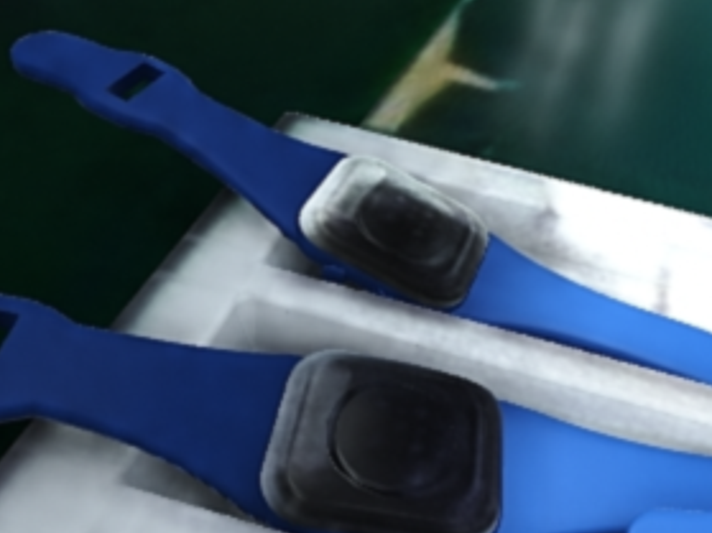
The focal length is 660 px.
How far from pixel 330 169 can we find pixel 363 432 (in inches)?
3.12

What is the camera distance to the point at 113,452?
126mm

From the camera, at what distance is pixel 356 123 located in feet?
0.846

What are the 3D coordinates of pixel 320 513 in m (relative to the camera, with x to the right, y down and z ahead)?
(-0.006, 0.045, 0.122)

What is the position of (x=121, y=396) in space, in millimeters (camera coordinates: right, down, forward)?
(-41, 24, 128)

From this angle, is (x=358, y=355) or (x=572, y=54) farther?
(x=572, y=54)

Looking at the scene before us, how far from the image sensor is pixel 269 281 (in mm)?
156

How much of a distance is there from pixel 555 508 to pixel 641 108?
0.207 metres

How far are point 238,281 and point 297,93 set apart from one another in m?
0.136

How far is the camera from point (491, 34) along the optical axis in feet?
1.034

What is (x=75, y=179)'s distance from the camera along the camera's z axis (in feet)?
0.743

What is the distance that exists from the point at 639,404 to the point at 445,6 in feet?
0.857

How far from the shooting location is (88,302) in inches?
7.49

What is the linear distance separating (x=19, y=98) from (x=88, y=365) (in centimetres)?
16.5

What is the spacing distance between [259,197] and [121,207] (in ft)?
0.219

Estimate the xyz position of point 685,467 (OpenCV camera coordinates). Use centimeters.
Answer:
(7.0, 4.3, 13.1)

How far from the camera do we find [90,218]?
0.214 meters

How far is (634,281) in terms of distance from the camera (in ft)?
0.597

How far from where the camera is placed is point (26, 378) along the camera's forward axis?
0.125m

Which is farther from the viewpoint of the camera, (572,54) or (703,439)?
(572,54)

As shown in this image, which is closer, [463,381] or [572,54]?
[463,381]
